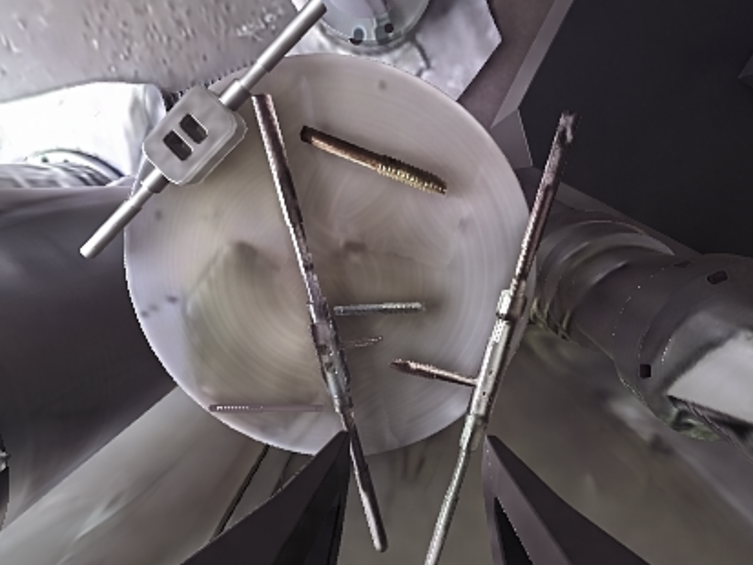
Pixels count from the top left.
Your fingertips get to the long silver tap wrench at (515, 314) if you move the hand 5.2 cm to the right, 0.3 cm up and 9.0 cm forward.
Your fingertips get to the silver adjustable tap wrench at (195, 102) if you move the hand 10.3 cm to the left, 10.5 cm up and 9.8 cm forward.
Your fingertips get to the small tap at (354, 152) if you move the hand 3.0 cm to the left, 8.3 cm up and 10.2 cm forward.
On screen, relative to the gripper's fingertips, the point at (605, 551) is lower.
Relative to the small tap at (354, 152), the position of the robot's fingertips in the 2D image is lower.
